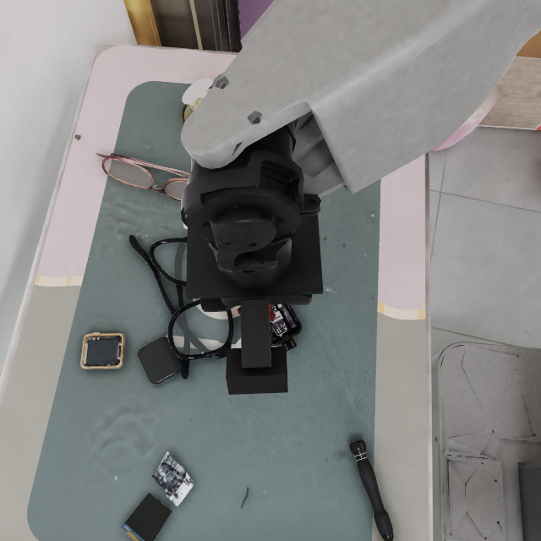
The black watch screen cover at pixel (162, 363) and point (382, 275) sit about 244mm from each other.
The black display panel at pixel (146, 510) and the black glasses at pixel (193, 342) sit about 157mm from each other.
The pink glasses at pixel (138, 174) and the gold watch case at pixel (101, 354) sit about 200mm from each other.
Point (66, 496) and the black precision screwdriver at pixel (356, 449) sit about 268mm from each other.
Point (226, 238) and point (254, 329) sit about 103mm from each other.
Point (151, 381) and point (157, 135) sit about 289mm from each other.
